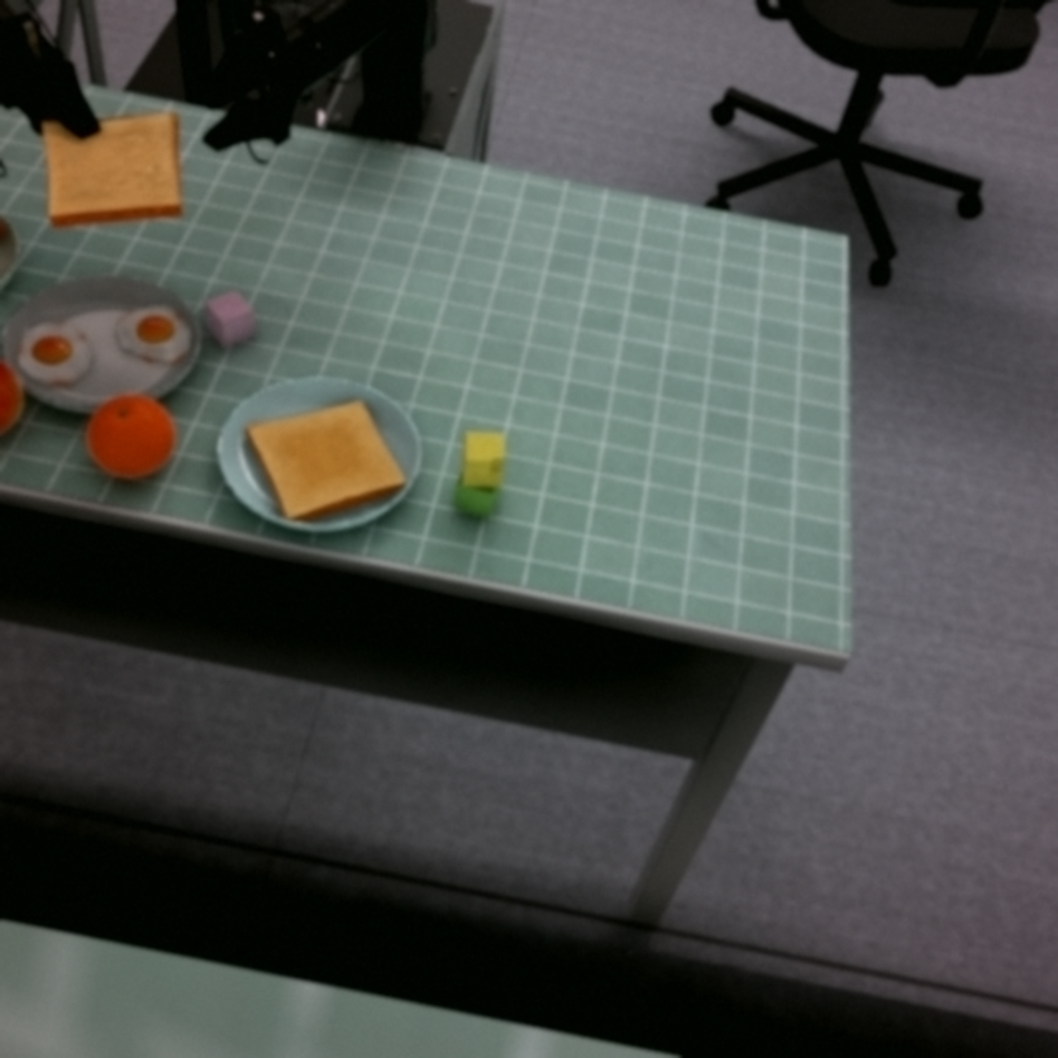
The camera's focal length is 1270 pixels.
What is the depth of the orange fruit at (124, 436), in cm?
106.3
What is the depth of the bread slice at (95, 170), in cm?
106.8
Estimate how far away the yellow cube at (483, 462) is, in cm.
112.3
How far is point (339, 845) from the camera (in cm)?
171.9
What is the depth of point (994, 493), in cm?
228.9
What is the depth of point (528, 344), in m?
1.306
